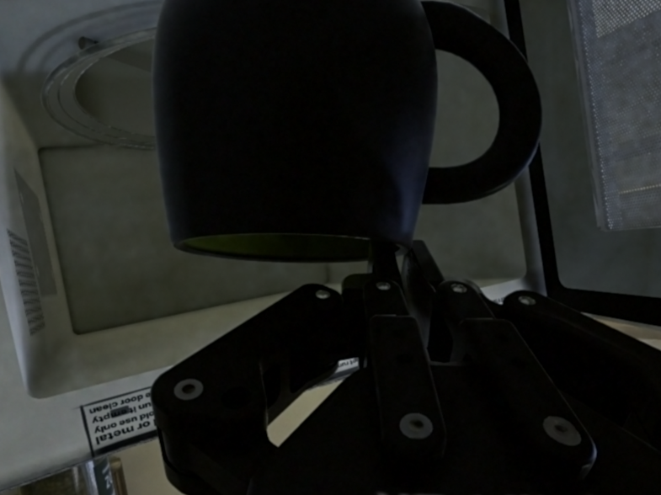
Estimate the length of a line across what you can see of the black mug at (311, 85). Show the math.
Actual span ≈ 13.2 cm
Opposite edges: (151, 85), (537, 85)
Apparent span = 537 - 151 = 386 px
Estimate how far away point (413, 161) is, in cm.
13.6
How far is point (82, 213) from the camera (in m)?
0.499
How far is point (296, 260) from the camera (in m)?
0.203
